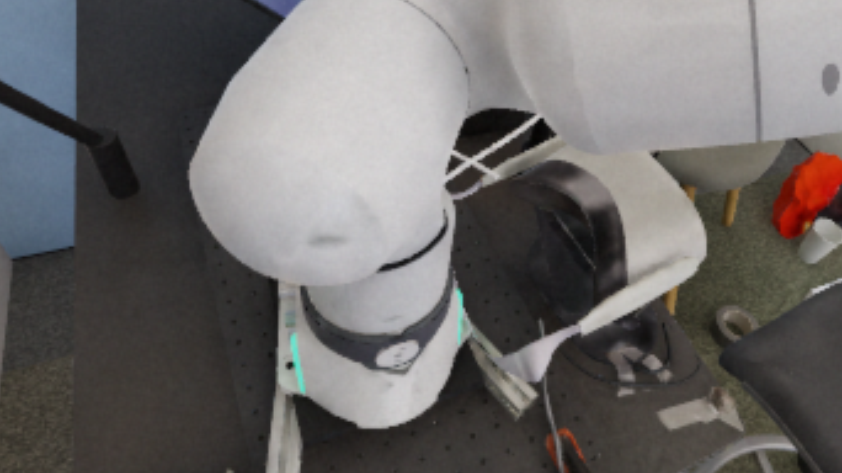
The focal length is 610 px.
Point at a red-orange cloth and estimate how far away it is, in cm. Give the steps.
Pixel: (830, 173)
Endpoints: (781, 236), (829, 155)
Span in pixels = √((829 − 781)² + (236 − 155)²) = 94 px
Physical span ≈ 27.1 cm
Distance = focal length × physical span / span in pixels = 610 × 27.1 / 94 = 175.9 cm
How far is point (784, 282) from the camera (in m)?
1.728
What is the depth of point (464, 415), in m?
0.588
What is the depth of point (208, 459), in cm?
54.8
